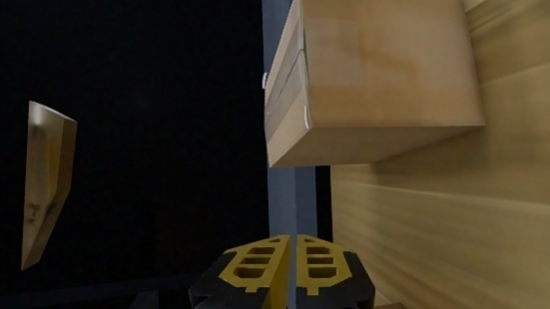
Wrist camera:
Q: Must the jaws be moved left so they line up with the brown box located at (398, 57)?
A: no
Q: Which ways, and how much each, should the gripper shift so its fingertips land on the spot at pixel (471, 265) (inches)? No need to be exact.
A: 5 inches to the right, 3 inches down and 2 inches forward
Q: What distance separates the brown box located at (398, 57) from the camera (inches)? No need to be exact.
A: 8 inches
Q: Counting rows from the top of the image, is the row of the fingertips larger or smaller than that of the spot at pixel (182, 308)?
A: smaller
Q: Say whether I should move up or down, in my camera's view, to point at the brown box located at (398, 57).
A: up
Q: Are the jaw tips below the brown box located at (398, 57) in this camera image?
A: yes
